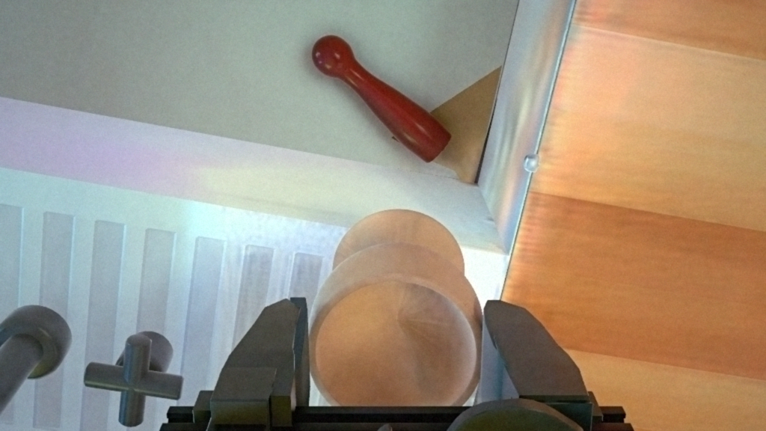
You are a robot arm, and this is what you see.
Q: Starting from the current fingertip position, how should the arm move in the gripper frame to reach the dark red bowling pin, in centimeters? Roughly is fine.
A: 0 cm to the right, 3 cm up, 16 cm forward
